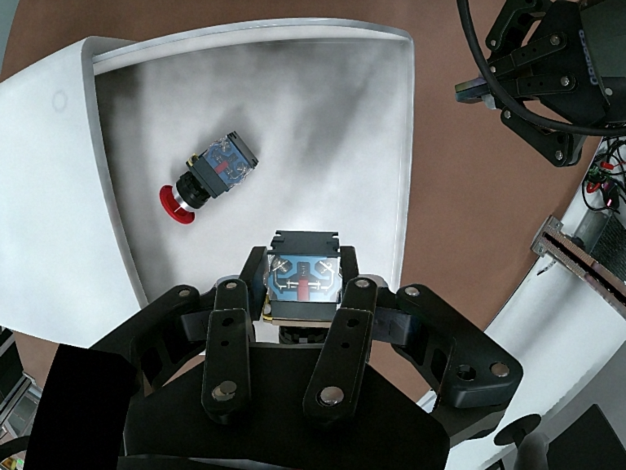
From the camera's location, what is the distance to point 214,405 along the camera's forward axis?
6.3 centimetres

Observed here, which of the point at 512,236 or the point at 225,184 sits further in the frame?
the point at 512,236

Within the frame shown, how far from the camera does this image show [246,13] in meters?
0.377

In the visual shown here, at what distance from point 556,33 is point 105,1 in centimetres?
60.8

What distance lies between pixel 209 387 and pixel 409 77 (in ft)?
0.773

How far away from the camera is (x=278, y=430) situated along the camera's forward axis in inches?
2.50

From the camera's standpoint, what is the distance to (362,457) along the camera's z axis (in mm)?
56

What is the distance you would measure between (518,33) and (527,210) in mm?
426

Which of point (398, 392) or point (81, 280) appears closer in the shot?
point (398, 392)

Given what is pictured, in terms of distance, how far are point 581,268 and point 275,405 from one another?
547 mm

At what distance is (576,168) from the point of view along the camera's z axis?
1.490 ft

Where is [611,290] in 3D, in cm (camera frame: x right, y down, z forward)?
(43.9, 8.2, 31.4)

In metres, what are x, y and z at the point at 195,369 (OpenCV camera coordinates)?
(-0.034, 0.039, 0.082)

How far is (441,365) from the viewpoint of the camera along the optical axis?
9.9cm

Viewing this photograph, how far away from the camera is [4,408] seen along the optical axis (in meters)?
0.614

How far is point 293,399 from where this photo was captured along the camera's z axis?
0.072m
